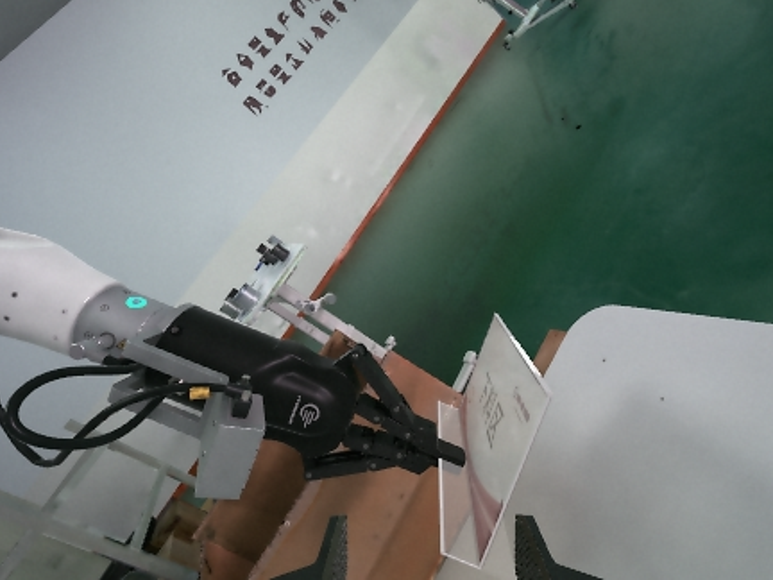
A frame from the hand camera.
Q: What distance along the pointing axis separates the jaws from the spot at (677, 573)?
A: 0.20 metres or so.
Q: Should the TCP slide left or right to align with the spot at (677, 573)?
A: Hmm, right.
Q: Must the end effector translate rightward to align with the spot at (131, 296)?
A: no
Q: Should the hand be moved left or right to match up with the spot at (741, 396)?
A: That's right.
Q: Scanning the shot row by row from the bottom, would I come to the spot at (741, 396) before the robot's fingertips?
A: No.
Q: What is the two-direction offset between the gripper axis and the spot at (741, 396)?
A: The gripper should go 0.29 metres to the right and 0.04 metres down.
